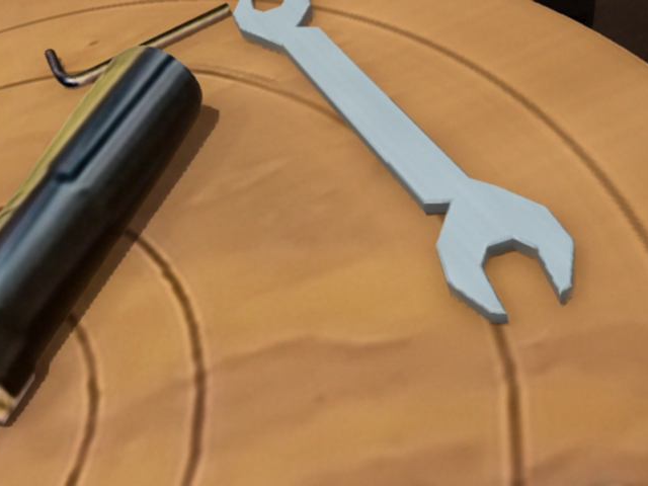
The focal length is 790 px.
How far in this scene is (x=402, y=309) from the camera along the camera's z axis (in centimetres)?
14.7

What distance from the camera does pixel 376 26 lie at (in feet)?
0.68

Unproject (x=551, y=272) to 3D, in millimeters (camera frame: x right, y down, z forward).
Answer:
(40, 5, 140)

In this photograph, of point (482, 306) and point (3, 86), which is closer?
point (482, 306)

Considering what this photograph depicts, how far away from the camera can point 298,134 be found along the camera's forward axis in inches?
7.33

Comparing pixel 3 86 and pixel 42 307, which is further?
pixel 3 86

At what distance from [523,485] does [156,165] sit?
0.339ft

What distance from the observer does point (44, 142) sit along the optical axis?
0.21m

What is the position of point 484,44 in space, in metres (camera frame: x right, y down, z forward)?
(0.039, -0.048, 0.192)

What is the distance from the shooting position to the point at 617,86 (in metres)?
0.17

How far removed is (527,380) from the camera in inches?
5.19

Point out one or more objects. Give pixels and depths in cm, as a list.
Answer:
- black handled screwdriver (101, 134): 16.9 cm
- light blue-grey wrench (342, 85): 18.7 cm
- dark hex key (154, 42): 22.2 cm

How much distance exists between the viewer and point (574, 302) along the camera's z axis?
0.14 meters

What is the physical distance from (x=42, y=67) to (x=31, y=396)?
0.385 feet

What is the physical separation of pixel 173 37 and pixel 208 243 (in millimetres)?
81

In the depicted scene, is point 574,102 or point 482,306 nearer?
point 482,306

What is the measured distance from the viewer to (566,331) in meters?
0.14

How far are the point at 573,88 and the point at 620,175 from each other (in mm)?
28
